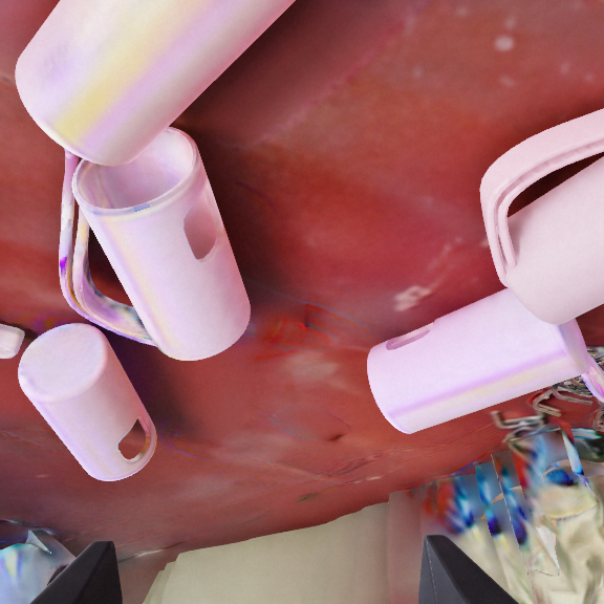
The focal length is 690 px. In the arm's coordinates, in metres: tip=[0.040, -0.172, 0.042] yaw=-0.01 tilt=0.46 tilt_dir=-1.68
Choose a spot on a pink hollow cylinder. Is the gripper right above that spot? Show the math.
Pink hollow cylinder: at (176, 247)
Spot straight below the gripper: (283, 132)
Error right in the picture ≈ -0.024 m
Error up in the picture ≈ -0.011 m
Picture right, in the arm's axes = (cos(yaw), sin(yaw)) = (cos(-0.01), sin(-0.01)) = (1.000, -0.010)
Picture up, in the arm's axes = (-sin(yaw), cos(yaw)) = (0.010, 1.000)
Move = error right × picture right + error up × picture up = -0.024 × (1.000, -0.010) + (-0.011) × (0.010, 1.000) = (-0.024, -0.011) m
Goal = tip + move = (0.040, -0.172) + (-0.024, -0.011) = (0.016, -0.183) m
Length of the move = √((-0.024)² + (-0.011)²) = 0.026 m
Lined up (within 0.02 m)? 0.026 ≥ 0.02, so no
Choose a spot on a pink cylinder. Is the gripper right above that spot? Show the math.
Pink cylinder: at (551, 271)
Spot straight below the gripper: (283, 132)
Error right in the picture ≈ 0.065 m
Error up in the picture ≈ -0.019 m
Picture right, in the arm's axes = (cos(yaw), sin(yaw)) = (cos(-0.01), sin(-0.01)) = (1.000, -0.010)
Picture up, in the arm's axes = (-sin(yaw), cos(yaw)) = (0.010, 1.000)
Move = error right × picture right + error up × picture up = 0.065 × (1.000, -0.010) + (-0.019) × (0.010, 1.000) = (0.065, -0.020) m
Goal = tip + move = (0.040, -0.172) + (0.065, -0.020) = (0.105, -0.192) m
Length of the move = √(0.065² + (-0.020)²) = 0.068 m
Lined up (within 0.02 m)? 0.068 ≥ 0.02, so no
